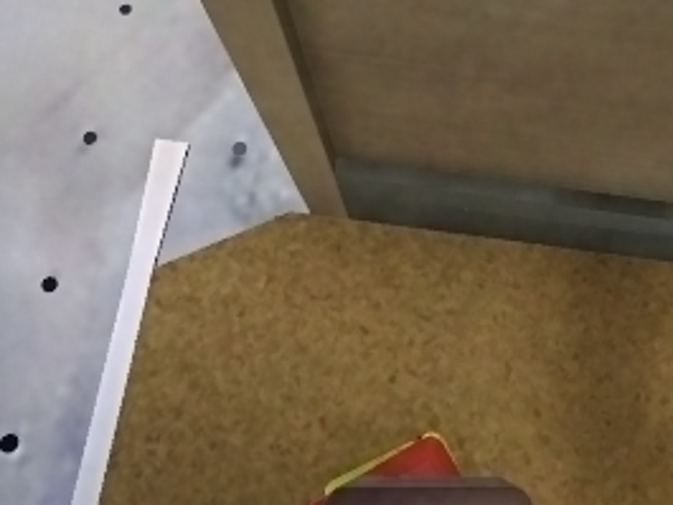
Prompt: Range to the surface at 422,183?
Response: ~218 mm.

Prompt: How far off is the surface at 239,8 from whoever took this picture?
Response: ~143 mm.

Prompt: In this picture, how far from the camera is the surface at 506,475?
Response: ~198 mm.

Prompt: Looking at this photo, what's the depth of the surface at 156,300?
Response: ~229 mm.

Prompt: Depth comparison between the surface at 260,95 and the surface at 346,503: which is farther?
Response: The surface at 260,95.

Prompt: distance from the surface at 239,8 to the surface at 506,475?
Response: ~149 mm.

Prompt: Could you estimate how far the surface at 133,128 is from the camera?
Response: ~481 mm.

